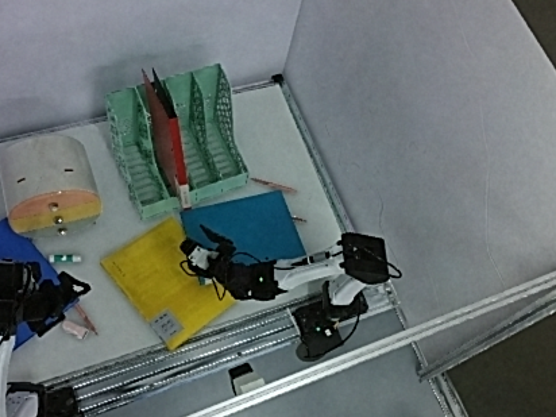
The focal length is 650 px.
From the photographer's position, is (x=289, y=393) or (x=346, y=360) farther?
(x=289, y=393)

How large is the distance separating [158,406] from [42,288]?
0.48 metres

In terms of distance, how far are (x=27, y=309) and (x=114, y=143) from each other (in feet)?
2.27

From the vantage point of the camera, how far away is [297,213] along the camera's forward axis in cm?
193.3

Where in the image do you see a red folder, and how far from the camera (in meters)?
(162,122), 1.638 meters

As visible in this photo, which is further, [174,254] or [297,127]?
[297,127]

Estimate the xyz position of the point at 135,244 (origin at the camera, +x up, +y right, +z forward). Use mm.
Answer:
(-101, -393, 1801)

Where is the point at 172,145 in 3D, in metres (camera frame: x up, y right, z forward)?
(0.155, -0.260, 1.605)

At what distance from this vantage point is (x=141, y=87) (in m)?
1.73

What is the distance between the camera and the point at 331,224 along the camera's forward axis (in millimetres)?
1934

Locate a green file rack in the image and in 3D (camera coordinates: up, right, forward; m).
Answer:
[181, 89], at (0.329, -0.267, 1.816)

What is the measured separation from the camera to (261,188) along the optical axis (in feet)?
6.40

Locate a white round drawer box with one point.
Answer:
(61, 180)

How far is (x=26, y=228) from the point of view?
1.67 m

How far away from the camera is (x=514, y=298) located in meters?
1.08

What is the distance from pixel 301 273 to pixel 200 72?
2.191 feet

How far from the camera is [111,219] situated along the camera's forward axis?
6.020ft

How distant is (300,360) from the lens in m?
1.73

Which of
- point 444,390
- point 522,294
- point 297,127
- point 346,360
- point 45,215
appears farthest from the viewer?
point 297,127

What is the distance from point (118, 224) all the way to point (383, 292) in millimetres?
777
